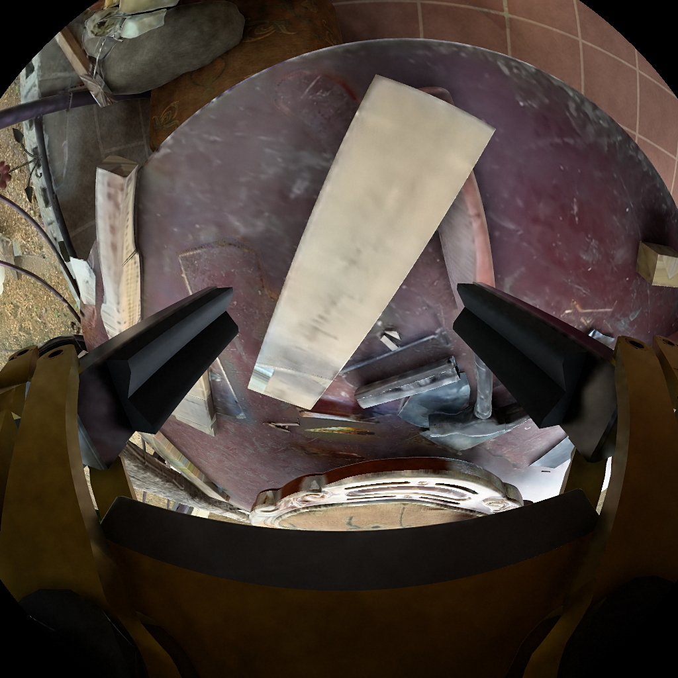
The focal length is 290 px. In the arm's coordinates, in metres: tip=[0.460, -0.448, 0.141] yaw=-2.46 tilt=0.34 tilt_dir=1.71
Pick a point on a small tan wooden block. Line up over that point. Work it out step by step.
Small tan wooden block: pixel (650, 263)
Where the gripper would land: (359, 253)
Offset right in the image ≈ 0.256 m
Offset up in the image ≈ 0.027 m, ignoring height (the point only appears below the landing spot because of the viewpoint)
Image right, in the arm's axes = (cos(yaw), sin(yaw)) = (cos(-2.46), sin(-2.46)) = (-0.777, -0.630)
Image up, in the arm's axes = (-sin(yaw), cos(yaw)) = (0.630, -0.777)
Move = offset right · image right + offset up · image up = 0.256 · (-0.777, -0.630) + 0.027 · (0.630, -0.777) = (-0.182, -0.182) m
Target = tip + move = (0.460, -0.448) + (-0.182, -0.182) = (0.278, -0.630) m
Length of the move = √((-0.182)² + (-0.182)²) = 0.257 m
Already lined up (within 0.02 m)? 0.257 ≥ 0.02, so no
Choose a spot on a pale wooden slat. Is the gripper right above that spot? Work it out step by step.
Pale wooden slat: pixel (322, 292)
Where the gripper would land: (359, 253)
Offset right in the image ≈ -0.025 m
Offset up in the image ≈ -0.029 m
Image right, in the arm's axes = (cos(yaw), sin(yaw)) = (cos(-2.46), sin(-2.46)) = (-0.777, -0.630)
Image up, in the arm's axes = (-sin(yaw), cos(yaw)) = (0.630, -0.777)
Move = offset right · image right + offset up · image up = -0.025 · (-0.777, -0.630) + (-0.029) · (0.630, -0.777) = (0.001, 0.038) m
Target = tip + move = (0.460, -0.448) + (0.001, 0.038) = (0.461, -0.410) m
Length of the move = √(0.001² + 0.038²) = 0.038 m
Lined up (within 0.02 m)? 0.038 ≥ 0.02, so no
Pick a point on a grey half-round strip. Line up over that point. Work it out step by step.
Grey half-round strip: pixel (438, 375)
Where the gripper would land: (359, 253)
Offset right in the image ≈ 0.074 m
Offset up in the image ≈ -0.123 m
Image right, in the arm's axes = (cos(yaw), sin(yaw)) = (cos(-2.46), sin(-2.46)) = (-0.777, -0.630)
Image up, in the arm's axes = (-sin(yaw), cos(yaw)) = (0.630, -0.777)
Move = offset right · image right + offset up · image up = 0.074 · (-0.777, -0.630) + (-0.123) · (0.630, -0.777) = (-0.135, 0.049) m
Target = tip + move = (0.460, -0.448) + (-0.135, 0.049) = (0.325, -0.399) m
Length of the move = √((-0.135)² + 0.049²) = 0.144 m
Already lined up (within 0.02 m)? 0.144 ≥ 0.02, so no
